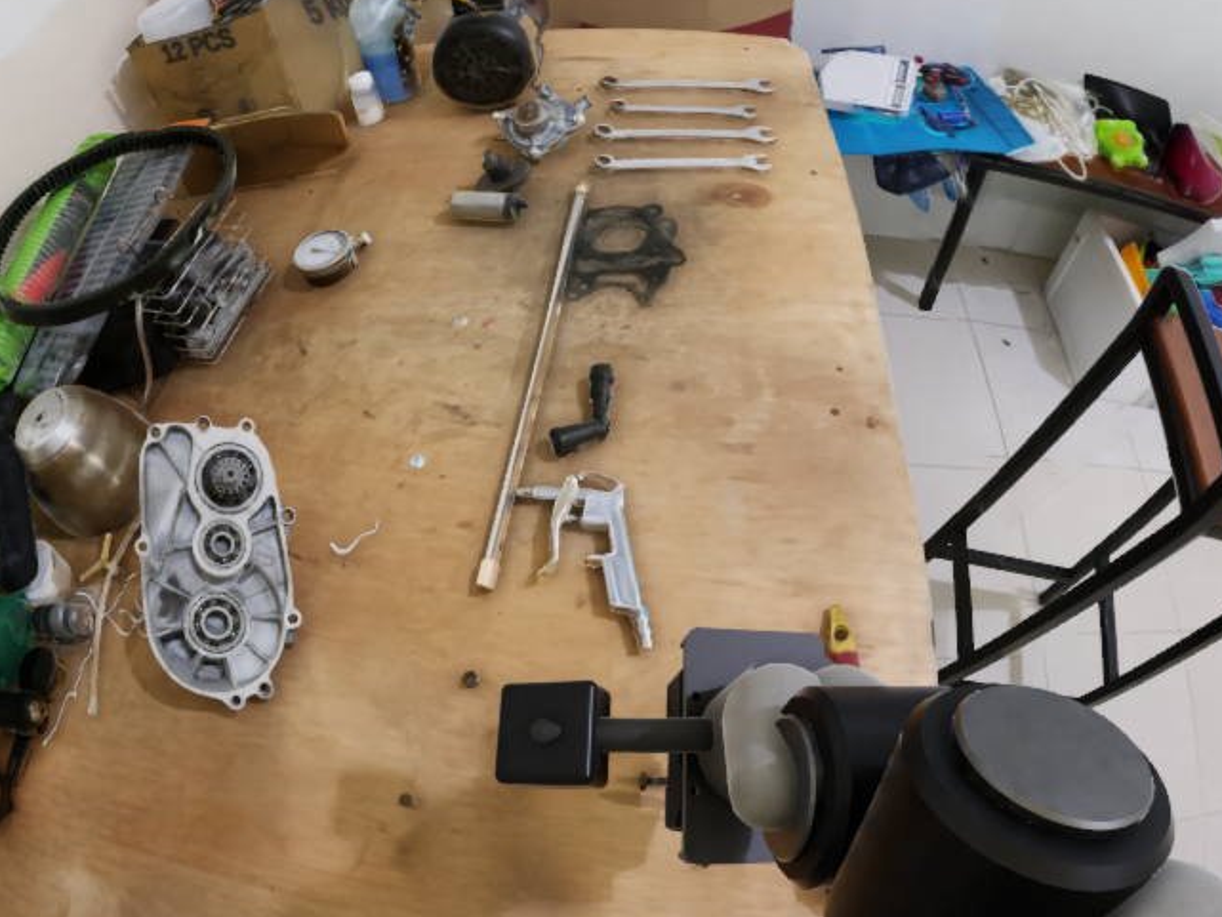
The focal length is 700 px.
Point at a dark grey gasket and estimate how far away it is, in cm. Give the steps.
Location: (591, 258)
Edge pixels: (573, 248), (686, 260)
Span in pixels = √((686 − 573)² + (260 − 248)²) = 114 px
Real span ≈ 10.3 cm
Depth = focal length × real span / span in pixels = 700 × 10.3 / 114 = 63.2 cm
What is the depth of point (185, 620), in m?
0.422
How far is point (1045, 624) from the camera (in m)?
0.690
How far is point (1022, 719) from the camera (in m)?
0.115
